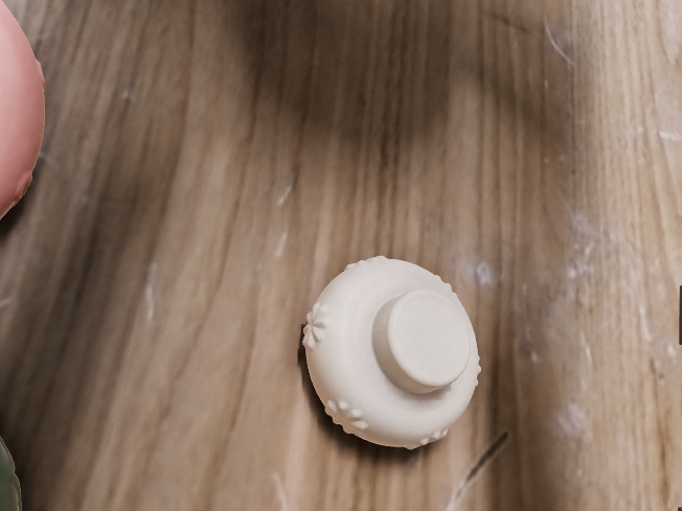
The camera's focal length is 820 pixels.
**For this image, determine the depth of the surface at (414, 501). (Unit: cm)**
roughly 22.4 cm

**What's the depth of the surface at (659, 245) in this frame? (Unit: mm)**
roughly 309 mm

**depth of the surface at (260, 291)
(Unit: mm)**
roughly 220 mm

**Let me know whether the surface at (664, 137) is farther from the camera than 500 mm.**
no

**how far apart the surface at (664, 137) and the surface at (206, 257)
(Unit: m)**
roughly 0.207 m

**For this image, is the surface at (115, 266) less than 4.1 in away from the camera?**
no

